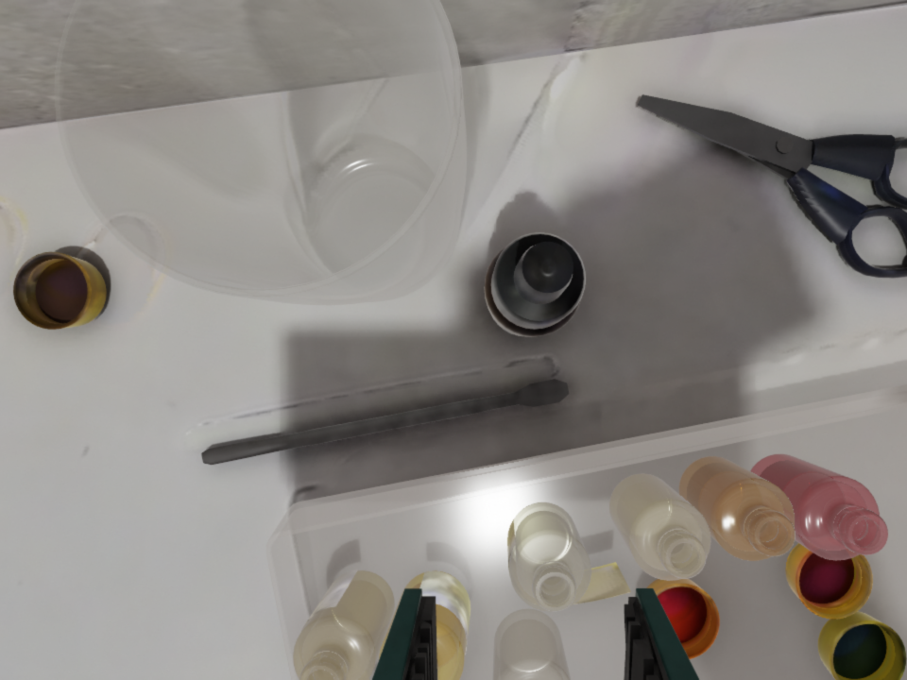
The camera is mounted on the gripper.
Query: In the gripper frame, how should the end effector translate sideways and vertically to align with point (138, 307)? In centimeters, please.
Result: left by 13.9; up by 6.5
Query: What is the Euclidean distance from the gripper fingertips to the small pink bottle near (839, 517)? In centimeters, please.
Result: 9.6
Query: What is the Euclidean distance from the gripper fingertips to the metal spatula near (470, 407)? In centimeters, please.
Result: 8.4
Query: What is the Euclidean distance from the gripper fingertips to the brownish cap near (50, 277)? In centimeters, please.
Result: 20.3
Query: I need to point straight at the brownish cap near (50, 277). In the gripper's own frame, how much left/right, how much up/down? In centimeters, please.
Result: left by 16.8; up by 7.7
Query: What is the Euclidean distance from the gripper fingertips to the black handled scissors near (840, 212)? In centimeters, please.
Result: 17.5
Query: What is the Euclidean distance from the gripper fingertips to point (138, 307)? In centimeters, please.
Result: 17.7
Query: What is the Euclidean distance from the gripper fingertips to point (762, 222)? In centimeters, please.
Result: 16.2
